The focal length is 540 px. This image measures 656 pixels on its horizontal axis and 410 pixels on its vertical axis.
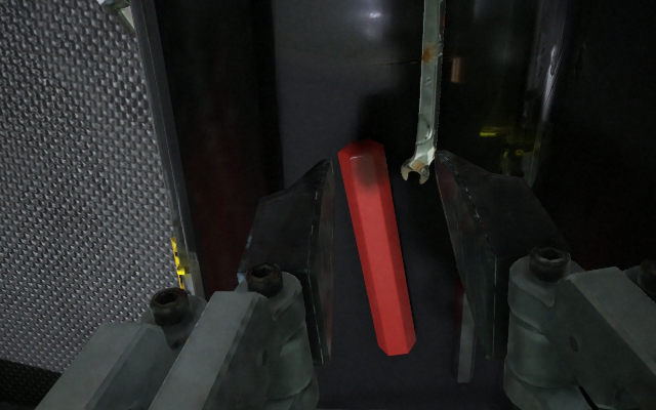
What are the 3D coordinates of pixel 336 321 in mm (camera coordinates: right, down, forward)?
(6, 78, 360)

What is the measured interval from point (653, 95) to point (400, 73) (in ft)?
0.388

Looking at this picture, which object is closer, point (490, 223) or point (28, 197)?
point (490, 223)

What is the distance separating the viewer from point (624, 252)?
22.3 cm

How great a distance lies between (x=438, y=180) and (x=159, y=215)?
237mm

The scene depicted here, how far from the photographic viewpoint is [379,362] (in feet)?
1.235

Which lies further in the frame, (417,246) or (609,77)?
(417,246)

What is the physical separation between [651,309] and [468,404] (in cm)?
37.0

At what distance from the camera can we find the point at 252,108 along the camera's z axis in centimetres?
26.6

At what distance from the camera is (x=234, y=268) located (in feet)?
0.782

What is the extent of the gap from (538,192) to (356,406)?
20.7cm

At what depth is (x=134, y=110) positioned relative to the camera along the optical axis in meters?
0.299

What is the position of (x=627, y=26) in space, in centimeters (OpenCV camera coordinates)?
(12.0, -7.1, 21.6)

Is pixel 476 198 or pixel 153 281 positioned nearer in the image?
pixel 476 198

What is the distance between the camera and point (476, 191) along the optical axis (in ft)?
0.328

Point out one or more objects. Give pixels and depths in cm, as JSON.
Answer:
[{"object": "silver wrench", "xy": [433, 92], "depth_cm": 28.0}, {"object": "red hexagonal bar", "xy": [379, 217], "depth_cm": 29.6}]

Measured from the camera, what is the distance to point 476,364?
374 mm

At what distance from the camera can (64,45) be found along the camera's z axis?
28.4cm
